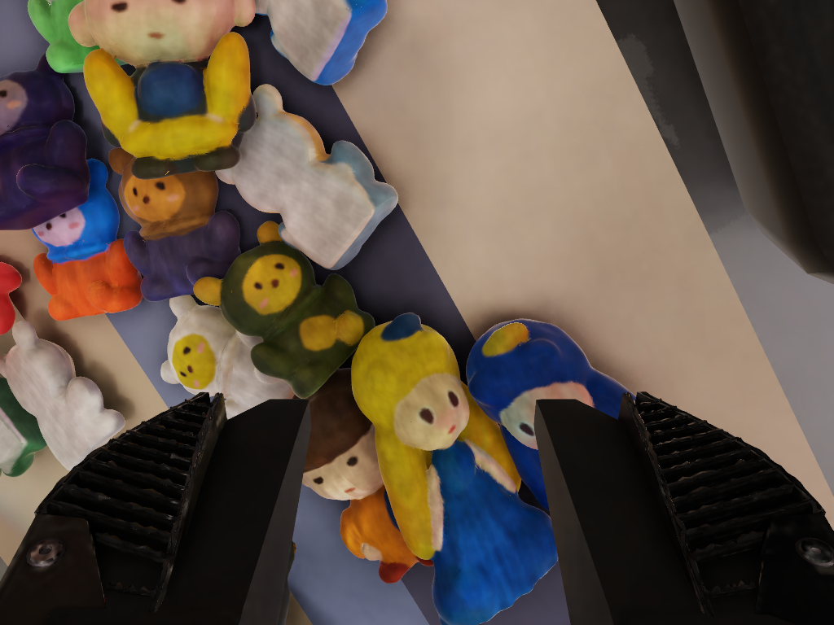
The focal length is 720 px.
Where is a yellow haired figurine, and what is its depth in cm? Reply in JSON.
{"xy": [455, 466], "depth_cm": 22.7}
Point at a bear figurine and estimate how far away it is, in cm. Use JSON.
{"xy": [290, 152], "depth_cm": 21.7}
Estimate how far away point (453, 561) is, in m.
0.228
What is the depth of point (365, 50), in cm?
22.2
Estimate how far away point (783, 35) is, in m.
0.357
